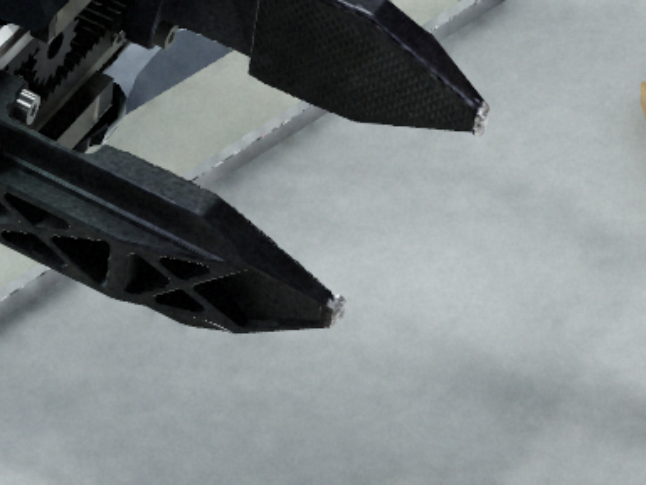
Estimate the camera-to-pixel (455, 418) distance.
71.0 centimeters.
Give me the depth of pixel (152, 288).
58.4 centimeters.
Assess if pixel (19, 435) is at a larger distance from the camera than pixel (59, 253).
Yep.
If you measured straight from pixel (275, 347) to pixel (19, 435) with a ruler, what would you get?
6.4 centimeters.
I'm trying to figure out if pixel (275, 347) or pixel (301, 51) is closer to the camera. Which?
Pixel (301, 51).
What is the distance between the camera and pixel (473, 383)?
72.0 centimeters.
